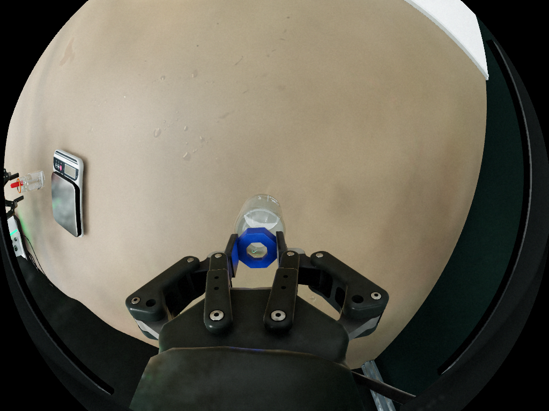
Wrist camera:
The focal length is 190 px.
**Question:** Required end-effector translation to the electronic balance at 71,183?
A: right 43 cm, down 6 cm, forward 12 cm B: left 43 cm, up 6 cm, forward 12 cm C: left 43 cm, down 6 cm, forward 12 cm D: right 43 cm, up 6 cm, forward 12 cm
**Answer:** B: left 43 cm, up 6 cm, forward 12 cm

